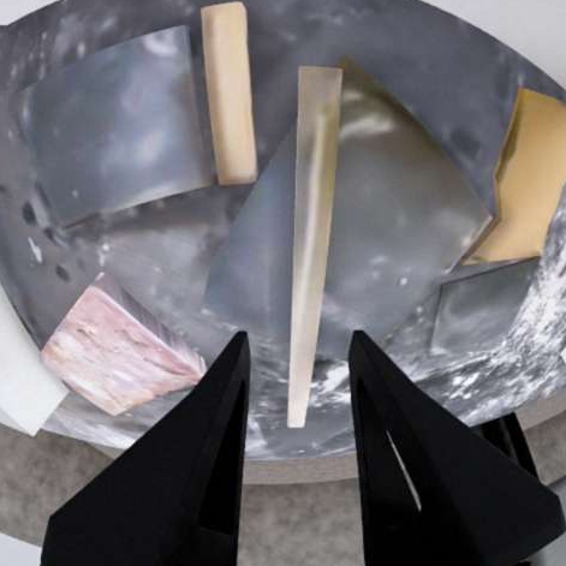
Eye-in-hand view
### Would you say the thin wooden stick at pixel (313, 263) is behind the pink marbled slab at pixel (113, 361), depth-wise, from the camera's view?
no

### In this picture, how far from the camera is the surface at (426, 216)?
around 76 millimetres

### Please determine whether the short wooden stick at pixel (237, 165) is closer to the camera than the surface at (79, 376).
yes

### What's the depth of the surface at (304, 365) in this frame?
around 106 millimetres

### How far is the pink marbled slab at pixel (113, 361) away from the surface at (494, 256)?
around 168 millimetres

### How far from the camera would you say the surface at (94, 207) is?
around 75 millimetres

### How distant is the short wooden stick at pixel (237, 165) from the surface at (139, 184)?
around 32 millimetres

### Tell me the distance from the viewpoint to the surface at (494, 256).
around 82 millimetres

